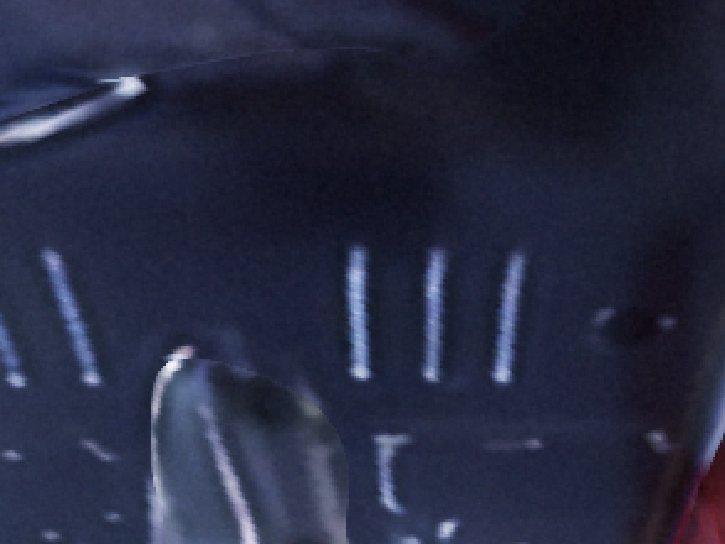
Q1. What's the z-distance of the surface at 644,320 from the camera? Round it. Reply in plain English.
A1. The depth of the surface at 644,320 is 9 centimeters.

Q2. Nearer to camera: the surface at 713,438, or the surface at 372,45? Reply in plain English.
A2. Of the surface at 713,438 and the surface at 372,45, nearest the camera position is the surface at 372,45.

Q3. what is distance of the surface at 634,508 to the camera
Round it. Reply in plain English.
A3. The surface at 634,508 appears at a camera distance of 10 centimeters.

